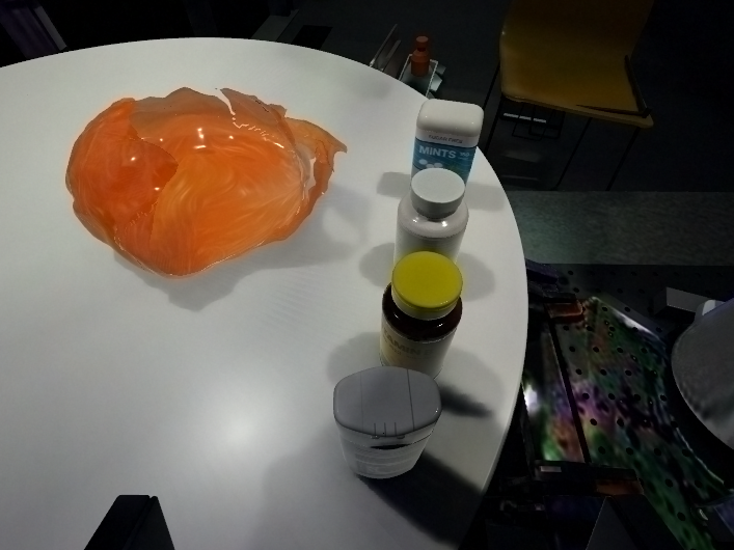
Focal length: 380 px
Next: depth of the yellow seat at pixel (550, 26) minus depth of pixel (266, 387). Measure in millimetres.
The yellow seat at pixel (550, 26) is 934 mm farther back.
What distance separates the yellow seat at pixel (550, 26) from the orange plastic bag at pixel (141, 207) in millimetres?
Estimated: 1418 mm.
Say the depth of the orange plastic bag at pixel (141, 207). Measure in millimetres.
Depth: 288 mm.
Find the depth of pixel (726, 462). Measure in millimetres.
Roughly 347 mm from the viewpoint.
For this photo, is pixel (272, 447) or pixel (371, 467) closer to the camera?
It's pixel (371, 467).
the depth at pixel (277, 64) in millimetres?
Maybe 605 mm.
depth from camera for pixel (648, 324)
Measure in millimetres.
The camera is 429 mm from pixel (648, 324).
